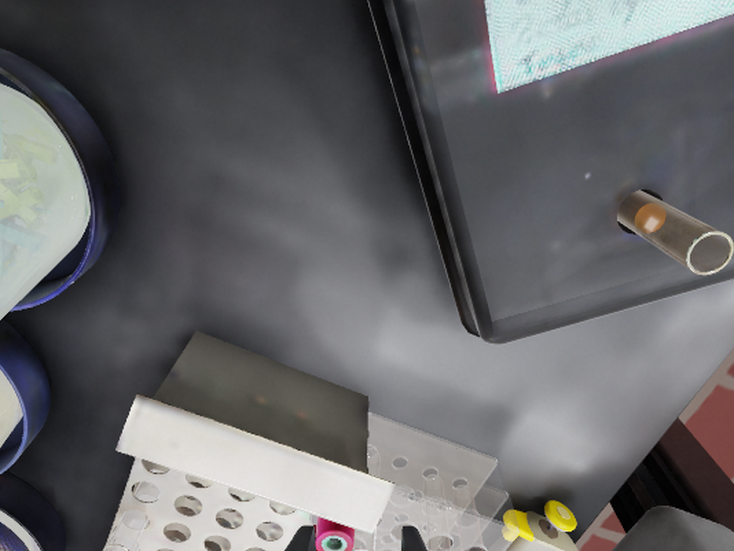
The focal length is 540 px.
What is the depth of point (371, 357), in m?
0.28
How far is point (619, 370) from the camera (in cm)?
28.5
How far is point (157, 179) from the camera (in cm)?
23.8
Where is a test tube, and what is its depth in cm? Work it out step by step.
Pixel: (660, 221)
Edges: (665, 252), (685, 213)
Apparent size = √((685 - 665)² + (252 - 213)²) = 44 px
Actual size ≈ 1.2 cm
Depth = focal length · actual size / apparent size = 540 · 1.2 / 44 = 14.7 cm
